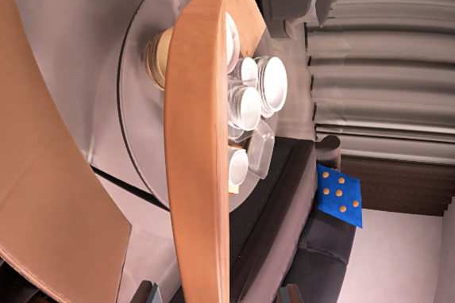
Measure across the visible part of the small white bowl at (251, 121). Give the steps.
Physical size ≈ 11.0 cm
Edges: (249, 87), (249, 130)
Apparent size = 130 - 87 = 43 px
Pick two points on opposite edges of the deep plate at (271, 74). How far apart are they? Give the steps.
Physical size ≈ 19.2 cm
Edges: (274, 57), (274, 111)
Apparent size = 111 - 57 = 54 px
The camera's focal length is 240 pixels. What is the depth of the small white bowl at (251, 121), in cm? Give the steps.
Distance = focal length × physical size / apparent size = 240 × 11.0 / 43 = 61.4 cm
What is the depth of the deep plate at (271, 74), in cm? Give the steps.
Distance = focal length × physical size / apparent size = 240 × 19.2 / 54 = 85.3 cm
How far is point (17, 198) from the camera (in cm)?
13.3
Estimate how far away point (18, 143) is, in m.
0.148
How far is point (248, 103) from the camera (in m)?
0.656
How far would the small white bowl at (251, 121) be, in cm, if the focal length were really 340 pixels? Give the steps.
Distance = focal length × physical size / apparent size = 340 × 11.0 / 43 = 87.0 cm
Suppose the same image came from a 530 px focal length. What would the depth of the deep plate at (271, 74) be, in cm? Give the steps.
Distance = focal length × physical size / apparent size = 530 × 19.2 / 54 = 188.4 cm
